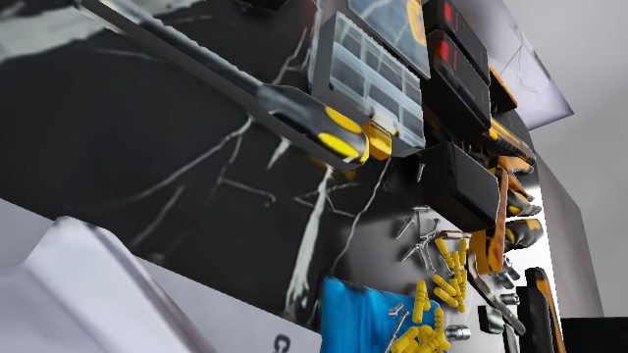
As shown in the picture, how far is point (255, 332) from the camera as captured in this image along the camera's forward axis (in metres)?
0.14

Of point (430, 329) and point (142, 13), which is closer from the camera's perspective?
point (142, 13)

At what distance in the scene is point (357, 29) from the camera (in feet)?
0.78

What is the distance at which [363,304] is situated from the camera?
0.18 metres

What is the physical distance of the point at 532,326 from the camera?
0.29 m

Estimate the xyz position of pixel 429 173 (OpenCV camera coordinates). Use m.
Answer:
(0.089, -0.003, 0.267)

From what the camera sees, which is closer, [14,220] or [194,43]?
[14,220]

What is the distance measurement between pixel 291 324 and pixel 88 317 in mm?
79

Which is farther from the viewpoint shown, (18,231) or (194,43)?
(194,43)

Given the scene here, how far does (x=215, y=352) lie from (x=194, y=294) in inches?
0.84

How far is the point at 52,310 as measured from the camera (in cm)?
9.6

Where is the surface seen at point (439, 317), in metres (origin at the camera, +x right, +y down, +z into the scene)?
(0.075, 0.085, 0.209)

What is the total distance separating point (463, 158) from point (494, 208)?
49 millimetres

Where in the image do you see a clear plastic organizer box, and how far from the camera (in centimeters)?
(381,105), 22.7 centimeters

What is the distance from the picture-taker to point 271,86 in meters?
0.17

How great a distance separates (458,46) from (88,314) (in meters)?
0.35

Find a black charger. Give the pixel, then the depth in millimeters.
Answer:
(457,201), 250 millimeters

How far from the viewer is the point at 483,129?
32.3 cm

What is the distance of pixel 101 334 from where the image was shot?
0.10 meters
